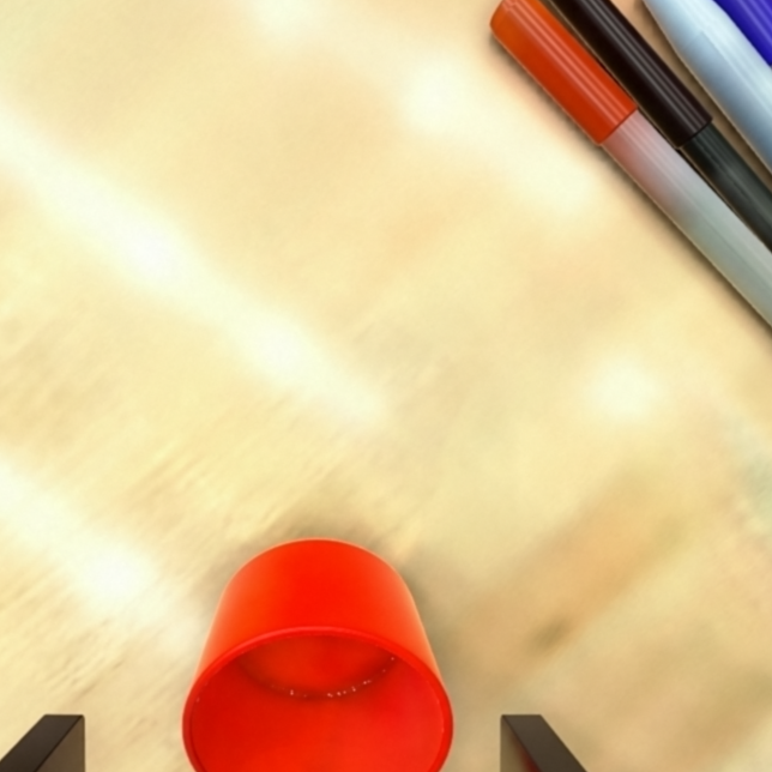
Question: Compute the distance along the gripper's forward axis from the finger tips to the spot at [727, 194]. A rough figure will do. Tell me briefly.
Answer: 1 in or so.

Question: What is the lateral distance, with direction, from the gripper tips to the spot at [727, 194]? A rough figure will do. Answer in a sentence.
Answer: It comes to 4 in to the right.

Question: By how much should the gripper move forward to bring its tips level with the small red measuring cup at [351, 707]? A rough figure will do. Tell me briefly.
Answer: Looks like 1 in.

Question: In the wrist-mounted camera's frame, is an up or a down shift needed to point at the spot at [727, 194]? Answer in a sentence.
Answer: That's a move up.

